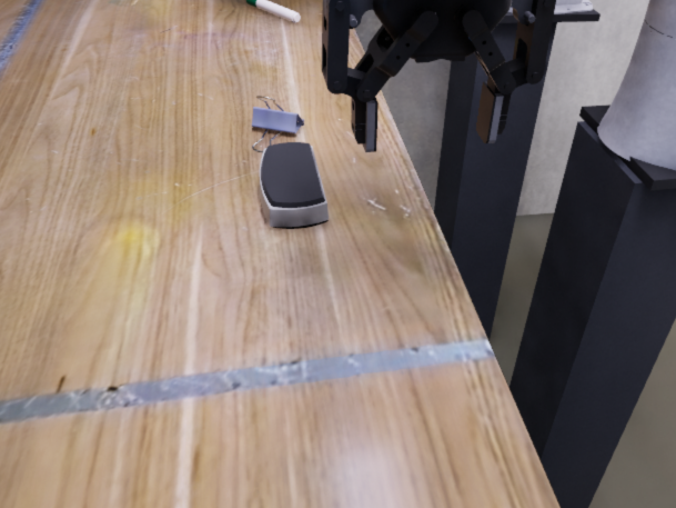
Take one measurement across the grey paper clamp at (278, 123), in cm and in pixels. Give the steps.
Physical span: about 5.8 cm
Edge pixels: (251, 123), (304, 123)
Span in pixels = 304 - 251 = 53 px
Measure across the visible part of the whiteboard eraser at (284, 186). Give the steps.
Physical span: about 5.7 cm
Edge pixels: (260, 193), (320, 178)
Span in pixels = sqrt((320 - 260)^2 + (193 - 178)^2) = 62 px
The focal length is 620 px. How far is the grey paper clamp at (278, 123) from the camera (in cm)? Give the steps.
Distance = focal length * physical span / span in pixels = 620 * 5.8 / 53 = 67.8 cm
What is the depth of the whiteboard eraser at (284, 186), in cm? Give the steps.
Distance = focal length * physical span / span in pixels = 620 * 5.7 / 62 = 57.0 cm
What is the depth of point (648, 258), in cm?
76.2
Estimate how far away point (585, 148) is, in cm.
77.4
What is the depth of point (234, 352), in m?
0.449
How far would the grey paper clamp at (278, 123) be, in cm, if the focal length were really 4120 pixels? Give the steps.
Distance = focal length * physical span / span in pixels = 4120 * 5.8 / 53 = 450.9 cm
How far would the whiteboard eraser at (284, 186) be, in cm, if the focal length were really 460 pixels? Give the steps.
Distance = focal length * physical span / span in pixels = 460 * 5.7 / 62 = 42.3 cm
